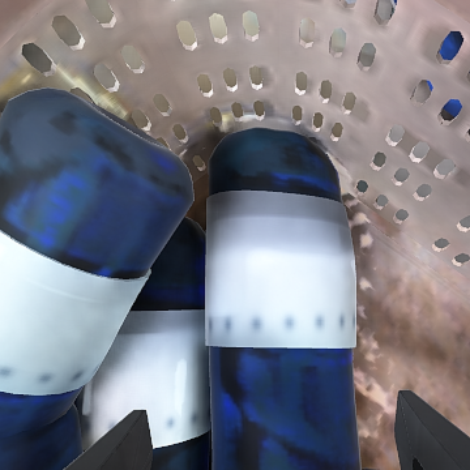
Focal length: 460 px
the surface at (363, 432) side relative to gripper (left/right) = Right
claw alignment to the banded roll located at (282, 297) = Right: 0.1 inches, then up: 0.7 inches
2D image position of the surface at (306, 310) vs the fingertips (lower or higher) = Higher
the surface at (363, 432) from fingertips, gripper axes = Right: 1.3 inches, then down: 2.0 inches, then forward: 1.7 inches
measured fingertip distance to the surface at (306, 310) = 1.3 inches
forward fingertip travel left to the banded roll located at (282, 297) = 1.1 inches
